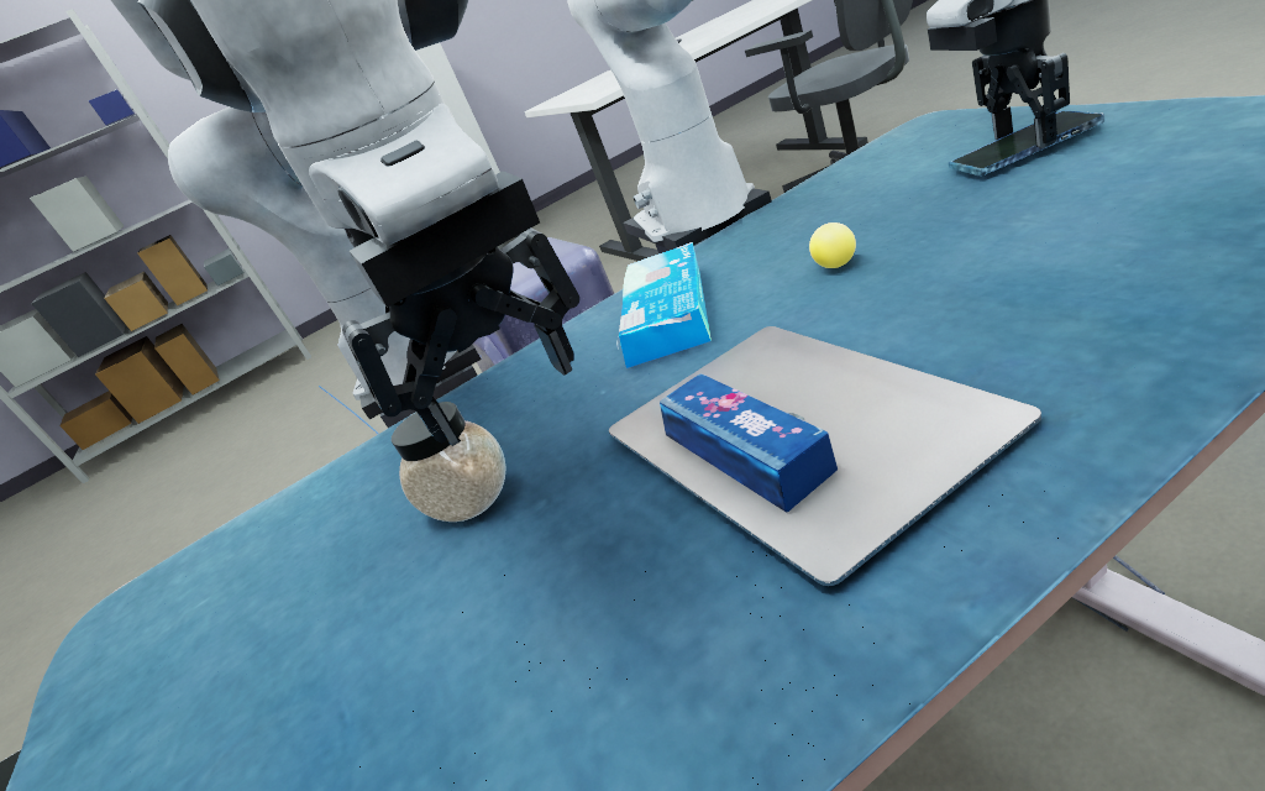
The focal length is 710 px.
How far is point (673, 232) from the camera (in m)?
1.084
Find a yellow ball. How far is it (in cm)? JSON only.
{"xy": [836, 251], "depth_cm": 79.6}
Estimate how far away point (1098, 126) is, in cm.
88.6
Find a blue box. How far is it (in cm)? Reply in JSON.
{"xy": [724, 431], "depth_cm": 55.0}
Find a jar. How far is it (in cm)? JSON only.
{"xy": [446, 477], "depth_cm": 63.4}
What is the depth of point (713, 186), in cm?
104.6
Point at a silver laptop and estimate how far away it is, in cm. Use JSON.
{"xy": [901, 444], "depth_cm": 52.4}
